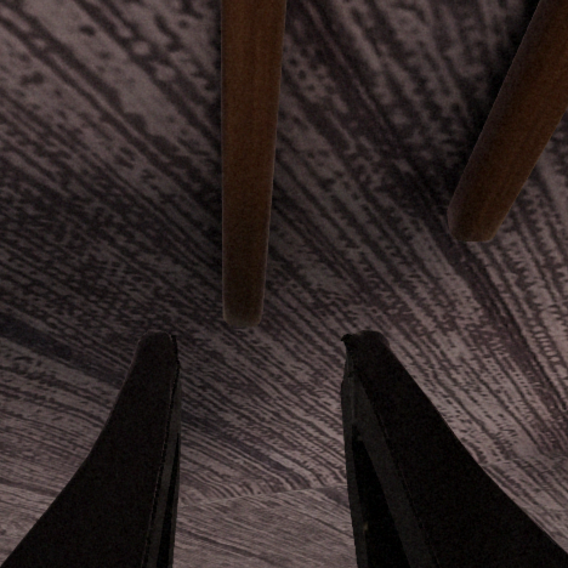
[request] Which way to the point at (433, 89) from the tool tip, left or right?
[reply] Right
[request] How far ahead of the fingertips, along the gripper's axis, is the point at (242, 249)?
[reply] Approx. 0.011 m
[request] How big is the sideways gap from the hand to the point at (242, 249), and which way?
[reply] Left 0.003 m
